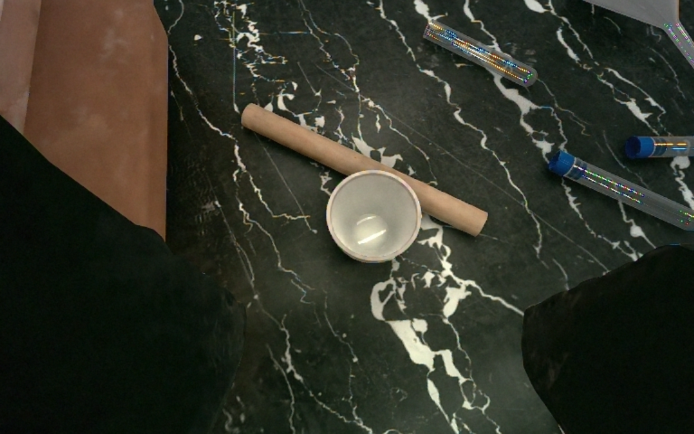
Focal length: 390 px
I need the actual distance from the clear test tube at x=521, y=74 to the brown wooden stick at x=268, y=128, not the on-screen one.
15.8 centimeters

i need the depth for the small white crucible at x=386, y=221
22.2 centimeters

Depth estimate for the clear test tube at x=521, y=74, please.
24.0 centimeters

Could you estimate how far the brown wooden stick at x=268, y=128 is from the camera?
22.7 centimeters

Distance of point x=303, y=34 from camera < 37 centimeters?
yes

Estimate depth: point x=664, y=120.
24.3 centimeters

